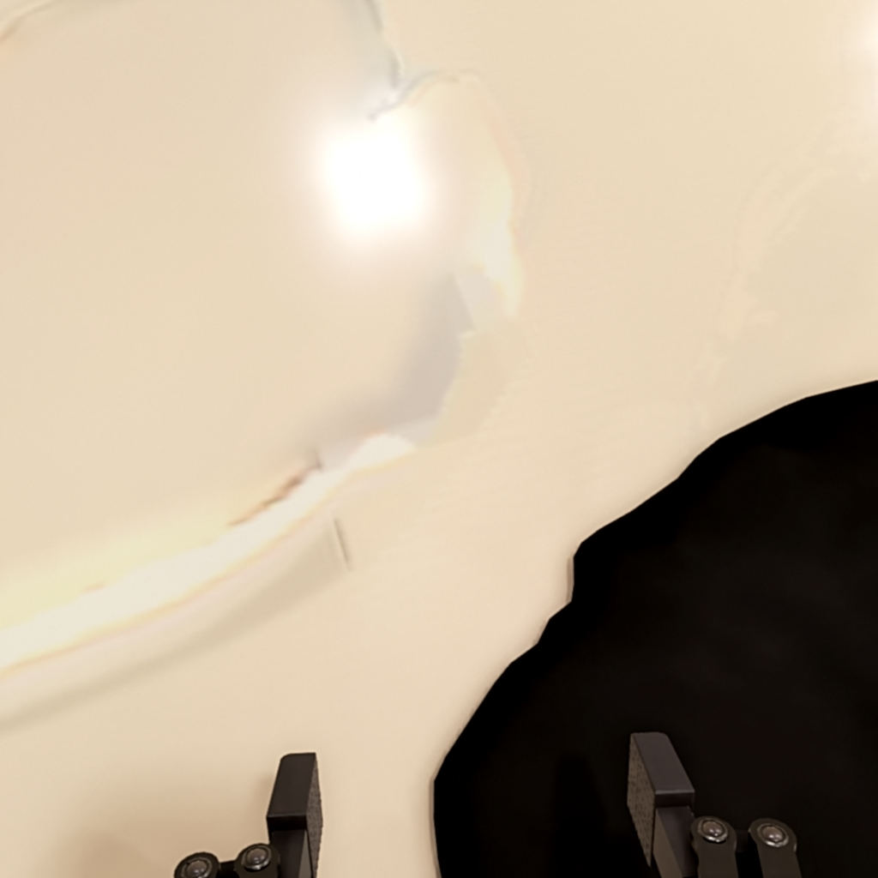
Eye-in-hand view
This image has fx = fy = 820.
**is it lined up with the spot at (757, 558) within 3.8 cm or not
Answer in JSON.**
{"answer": false}

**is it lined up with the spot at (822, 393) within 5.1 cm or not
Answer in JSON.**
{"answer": false}

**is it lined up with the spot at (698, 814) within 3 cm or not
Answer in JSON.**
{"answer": false}

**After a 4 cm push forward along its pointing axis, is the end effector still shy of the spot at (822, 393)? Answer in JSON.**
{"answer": true}

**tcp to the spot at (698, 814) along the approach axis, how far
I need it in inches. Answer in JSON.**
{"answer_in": 0.8}

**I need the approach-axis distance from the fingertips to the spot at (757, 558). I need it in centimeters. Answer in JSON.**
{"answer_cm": 6.2}

